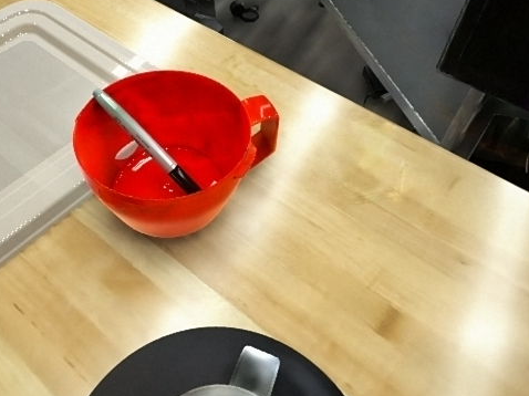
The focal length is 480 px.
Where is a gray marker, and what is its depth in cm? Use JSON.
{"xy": [141, 133], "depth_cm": 38.9}
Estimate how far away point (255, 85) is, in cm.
51.5
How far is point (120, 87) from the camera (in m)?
0.40
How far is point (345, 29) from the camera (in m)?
1.82
